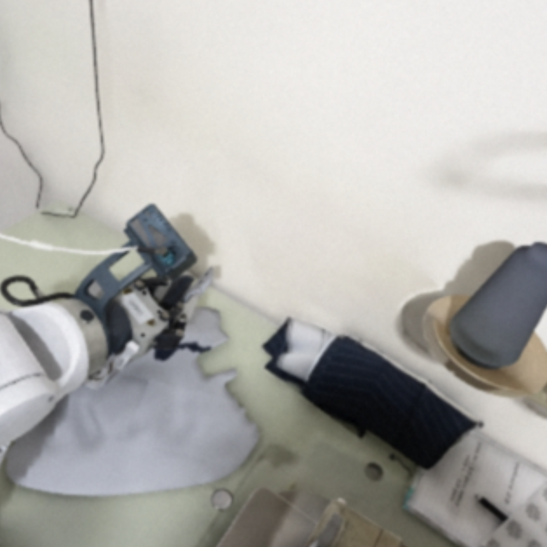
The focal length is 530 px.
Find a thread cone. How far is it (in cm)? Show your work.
Pixel: (492, 317)
Opposite edges: (486, 281), (535, 327)
Size in the image = sqrt((535 - 486)^2 + (327 - 281)^2) = 67 px
Actual size: about 5.9 cm
Distance = focal length * actual size / size in the image = 530 * 5.9 / 67 = 46.7 cm
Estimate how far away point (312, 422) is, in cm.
75.1
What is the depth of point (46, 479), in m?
0.632
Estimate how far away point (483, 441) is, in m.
0.747
